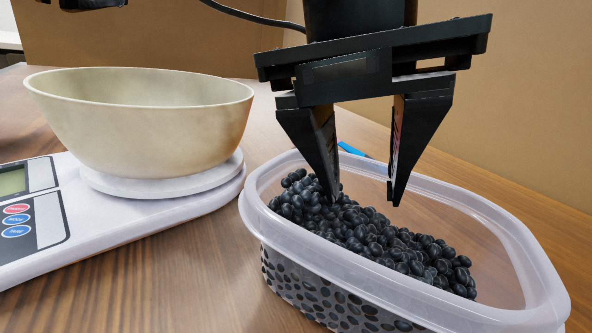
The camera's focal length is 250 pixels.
**How much further from the camera does the cream bowl located at (138, 101) appear to be than the spot at pixel (215, 138)?**
8 cm.

**how far away is the spot at pixel (393, 46) from the camera in this shot**
10 cm.

**I'd like to know which is nearer the camera: the spot at pixel (549, 215) or the spot at pixel (260, 282).**
The spot at pixel (260, 282).

**Which one's further back, the spot at pixel (111, 176) or the spot at pixel (144, 136)?**
The spot at pixel (111, 176).

**Camera distance of the spot at pixel (181, 58)?**
87 cm.

**Between the cream bowl located at (138, 101) and the spot at pixel (260, 282), how far is it?**
24 cm.

**Length of the straight line joining the spot at pixel (181, 58) and the spot at pixel (549, 215)?**
102 cm.

